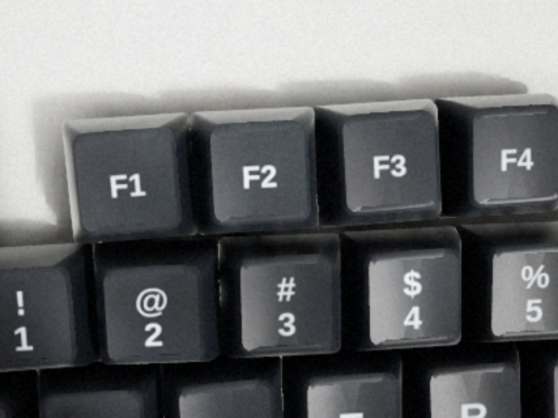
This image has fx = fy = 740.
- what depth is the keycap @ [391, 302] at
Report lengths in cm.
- I'd estimate 10 cm.
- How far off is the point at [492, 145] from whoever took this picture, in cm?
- Estimated at 10 cm.
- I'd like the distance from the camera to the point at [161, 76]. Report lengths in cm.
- Around 11 cm.
